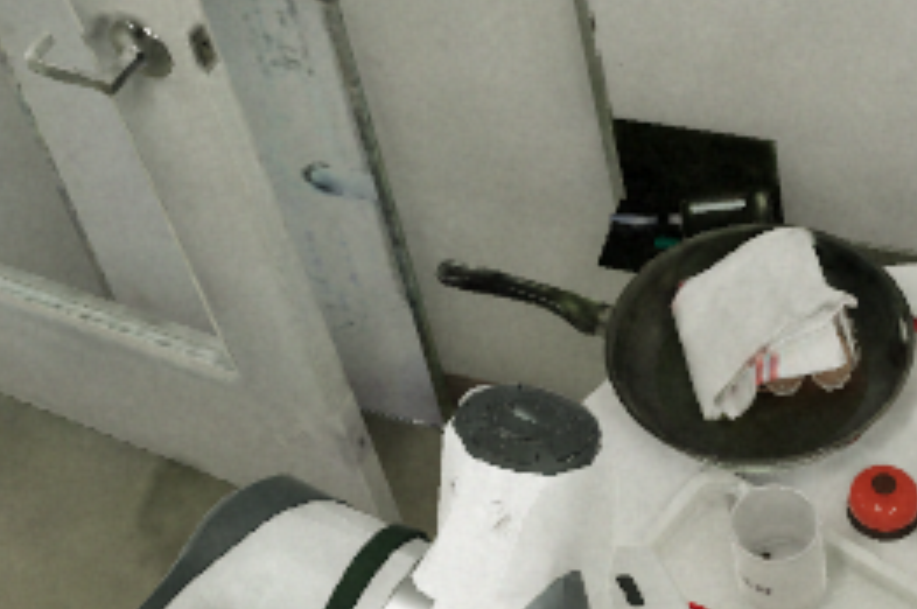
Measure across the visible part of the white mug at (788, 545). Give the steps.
True size ≈ 7.8 cm
Endpoints: (733, 552), (822, 541)
Size in the image = sqrt((822 - 733)^2 + (552 - 541)^2) = 90 px
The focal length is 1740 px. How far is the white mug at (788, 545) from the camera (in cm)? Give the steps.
Depth = focal length * true size / size in the image = 1740 * 7.8 / 90 = 150.8 cm
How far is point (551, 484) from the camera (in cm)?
77.1
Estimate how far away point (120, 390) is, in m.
2.694
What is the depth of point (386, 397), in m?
2.730
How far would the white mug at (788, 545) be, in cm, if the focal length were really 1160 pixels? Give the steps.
Depth = focal length * true size / size in the image = 1160 * 7.8 / 90 = 100.5 cm
